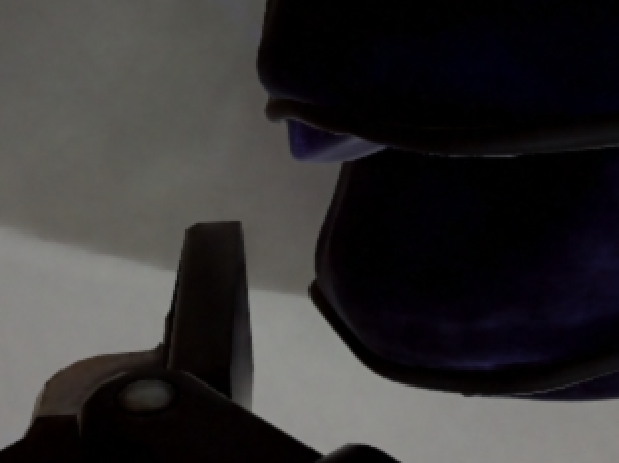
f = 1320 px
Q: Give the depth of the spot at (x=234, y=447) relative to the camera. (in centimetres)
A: 10.6 cm.
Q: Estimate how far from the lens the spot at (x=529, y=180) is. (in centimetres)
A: 22.6 cm.
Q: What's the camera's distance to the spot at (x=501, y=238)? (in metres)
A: 0.227 m.
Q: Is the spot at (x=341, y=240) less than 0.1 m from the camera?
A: No.
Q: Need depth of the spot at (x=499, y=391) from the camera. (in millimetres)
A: 229 mm.
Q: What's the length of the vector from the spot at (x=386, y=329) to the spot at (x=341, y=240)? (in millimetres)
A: 23 mm.
